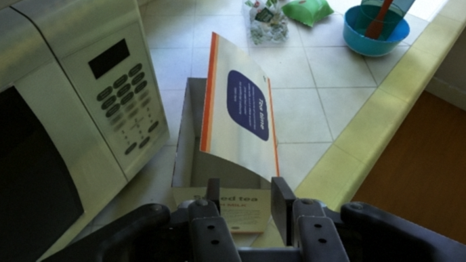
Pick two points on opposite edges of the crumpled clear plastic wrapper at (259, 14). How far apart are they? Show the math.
Actual size ≈ 8.5 cm
Edges: (243, 17), (283, 12)
Size in pixels = √((283 - 243)² + (17 - 12)²) = 40 px
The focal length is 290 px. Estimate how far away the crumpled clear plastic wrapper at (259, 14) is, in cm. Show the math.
Depth = focal length · actual size / size in pixels = 290 · 8.5 / 40 = 61.6 cm
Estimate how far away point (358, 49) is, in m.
0.544
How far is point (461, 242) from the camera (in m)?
1.162
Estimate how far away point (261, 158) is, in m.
0.239
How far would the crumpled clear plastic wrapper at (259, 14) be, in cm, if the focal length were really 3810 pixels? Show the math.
Depth = focal length · actual size / size in pixels = 3810 · 8.5 / 40 = 809.6 cm
